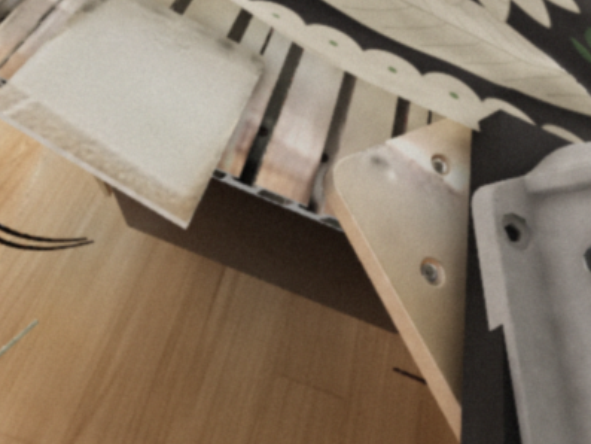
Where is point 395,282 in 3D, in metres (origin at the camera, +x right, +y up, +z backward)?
(0.042, -0.022, -0.178)

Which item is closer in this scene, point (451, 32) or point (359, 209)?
point (359, 209)

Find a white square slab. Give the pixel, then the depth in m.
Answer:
[154,121], 0.150 m

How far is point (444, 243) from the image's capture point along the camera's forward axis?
0.19 m

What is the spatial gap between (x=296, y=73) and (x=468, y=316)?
0.506 ft

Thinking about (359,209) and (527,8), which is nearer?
(359,209)

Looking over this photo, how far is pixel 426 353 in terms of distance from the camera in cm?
17.9

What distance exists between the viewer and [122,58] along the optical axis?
15.1 centimetres

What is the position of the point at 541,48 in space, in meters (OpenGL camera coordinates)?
(0.201, 0.154, -0.296)

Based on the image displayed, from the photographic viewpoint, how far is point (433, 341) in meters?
0.18

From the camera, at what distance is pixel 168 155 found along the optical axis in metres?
0.15

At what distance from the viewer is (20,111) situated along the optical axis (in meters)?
0.12

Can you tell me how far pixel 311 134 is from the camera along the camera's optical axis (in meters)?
0.20

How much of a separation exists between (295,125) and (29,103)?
0.449ft

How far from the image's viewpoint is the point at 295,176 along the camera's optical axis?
7.33 inches

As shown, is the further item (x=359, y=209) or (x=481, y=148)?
(x=481, y=148)

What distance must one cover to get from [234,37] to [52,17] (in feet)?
0.35

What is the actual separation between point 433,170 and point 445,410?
11.3 cm
